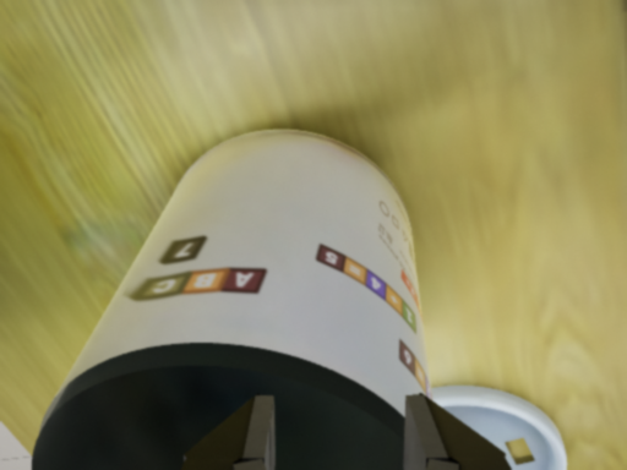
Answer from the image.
For point [86, 355] versus point [124, 437], closer to the camera is point [86, 355].
The depth offset of point [285, 468] relative to point [167, 305] is 138 millimetres.
Point [343, 302] appears at a camera distance of 256 millimetres.
Seen from the camera, point [200, 185] lies at a depth of 350 millimetres.
The distance from the camera to point [414, 273] is 355 millimetres.
